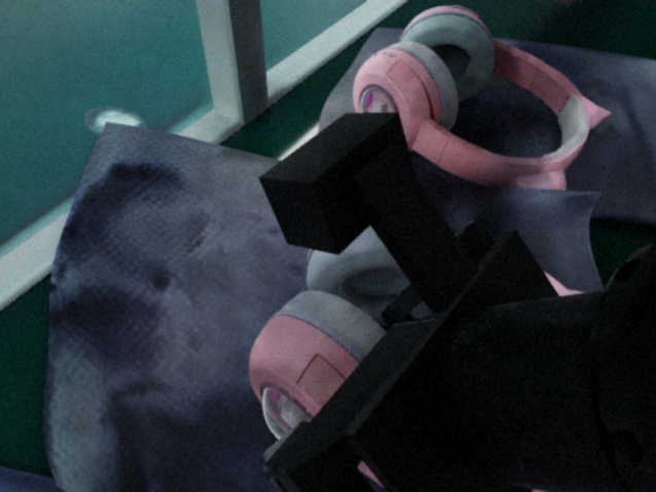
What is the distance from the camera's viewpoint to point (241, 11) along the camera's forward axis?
46.9 cm

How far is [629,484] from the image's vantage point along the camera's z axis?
0.122 m

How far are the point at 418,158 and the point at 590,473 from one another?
1.262 ft

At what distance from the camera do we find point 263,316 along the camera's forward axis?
377 mm

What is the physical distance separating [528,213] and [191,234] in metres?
0.258

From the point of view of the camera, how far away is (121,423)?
326 millimetres

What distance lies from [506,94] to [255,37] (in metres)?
0.257

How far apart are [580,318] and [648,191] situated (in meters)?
0.388

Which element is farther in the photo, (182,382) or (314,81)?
(314,81)

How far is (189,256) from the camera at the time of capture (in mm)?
414

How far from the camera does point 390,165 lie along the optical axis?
161 millimetres

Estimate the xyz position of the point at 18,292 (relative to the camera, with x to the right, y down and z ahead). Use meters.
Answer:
(-0.219, 0.033, 0.399)

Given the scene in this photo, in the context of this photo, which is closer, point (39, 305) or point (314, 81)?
point (39, 305)

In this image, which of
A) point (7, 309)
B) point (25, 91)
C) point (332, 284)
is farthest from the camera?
point (25, 91)

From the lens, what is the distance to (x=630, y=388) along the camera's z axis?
0.387 ft

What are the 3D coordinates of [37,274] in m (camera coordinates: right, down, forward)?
(-0.212, 0.021, 0.411)

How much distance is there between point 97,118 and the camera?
0.545 m
